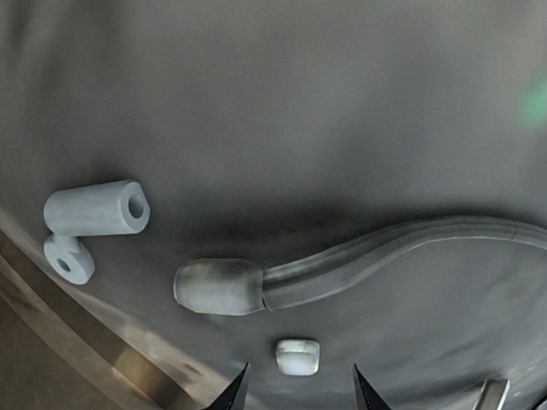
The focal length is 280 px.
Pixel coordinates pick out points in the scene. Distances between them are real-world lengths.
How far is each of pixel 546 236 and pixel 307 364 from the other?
0.10 m

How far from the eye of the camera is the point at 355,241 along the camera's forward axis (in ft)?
0.22

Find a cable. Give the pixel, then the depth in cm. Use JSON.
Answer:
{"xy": [196, 282], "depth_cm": 6.8}

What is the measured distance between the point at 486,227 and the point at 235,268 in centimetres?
6.6

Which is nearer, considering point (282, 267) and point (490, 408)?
point (282, 267)

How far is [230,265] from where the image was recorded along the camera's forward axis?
0.230ft

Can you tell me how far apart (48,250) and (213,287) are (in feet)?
0.25

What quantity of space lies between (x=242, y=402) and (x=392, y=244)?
0.236 ft

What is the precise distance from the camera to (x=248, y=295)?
0.215 feet

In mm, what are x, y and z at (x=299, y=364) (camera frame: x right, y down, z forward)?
(9, 65, 102)

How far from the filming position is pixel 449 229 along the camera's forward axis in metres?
0.06

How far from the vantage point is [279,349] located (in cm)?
9.9

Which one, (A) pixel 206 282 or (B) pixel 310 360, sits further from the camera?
(B) pixel 310 360

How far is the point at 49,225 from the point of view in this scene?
0.233ft

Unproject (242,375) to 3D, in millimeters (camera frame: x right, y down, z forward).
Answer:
(-12, 59, 85)

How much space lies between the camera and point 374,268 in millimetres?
63

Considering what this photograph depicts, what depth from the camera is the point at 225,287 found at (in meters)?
0.07
